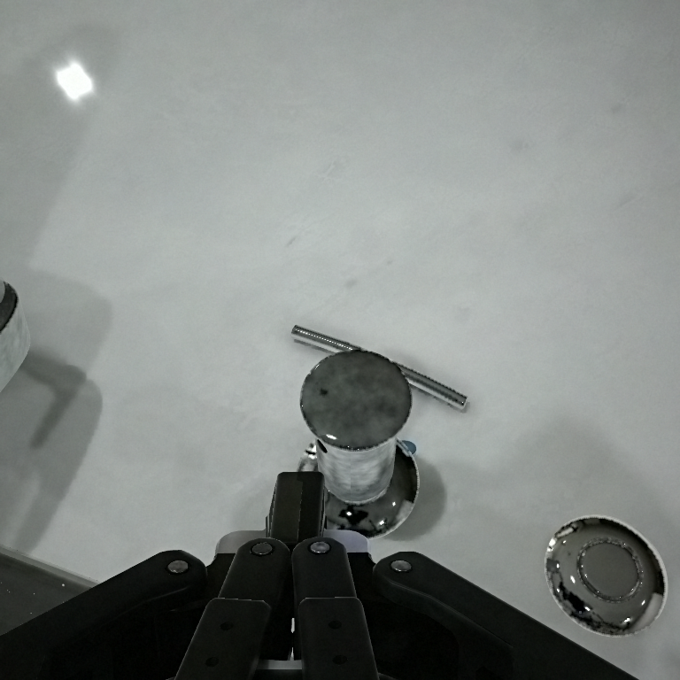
Query: Distance from camera to the round chrome disc located at <607, 561> minus distance to the flanged chrome cylinder located at <364, 405>: what is it? (Unit: cm)
Result: ~4.2 centimetres
Query: Depth estimate for the thin chrome rod located at <417, 382>, please. (Unit: cm)
Result: ~33.8 centimetres
Query: Estimate how far from the lens pixel <501, 187> is. (Unit: cm)
Result: ~40.7 centimetres
Query: What is the depth value of pixel <204, 180>? (Unit: cm)
Result: ~41.2 centimetres
